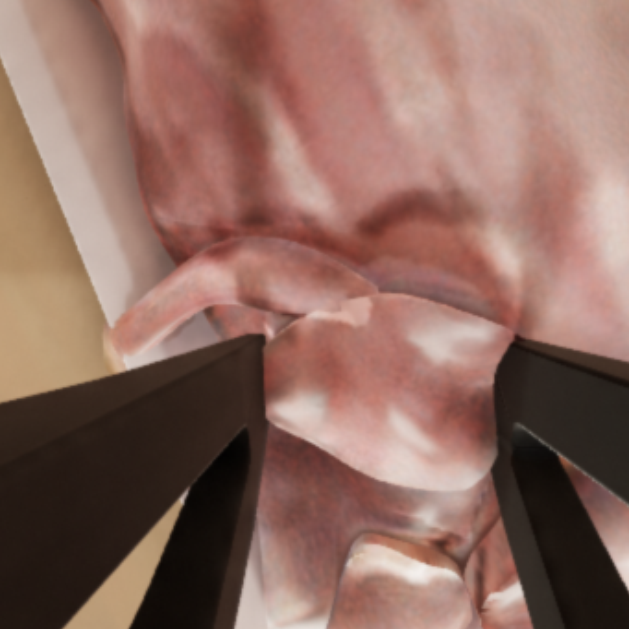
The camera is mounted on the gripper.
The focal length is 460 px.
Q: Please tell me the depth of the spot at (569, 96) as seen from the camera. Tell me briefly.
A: About 6 cm.
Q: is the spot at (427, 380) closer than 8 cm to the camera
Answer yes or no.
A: yes
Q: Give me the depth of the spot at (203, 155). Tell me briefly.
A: About 7 cm from the camera.
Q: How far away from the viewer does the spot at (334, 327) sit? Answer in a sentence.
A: It's about 6 cm away.
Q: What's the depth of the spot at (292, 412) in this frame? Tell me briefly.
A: Somewhere near 7 cm.
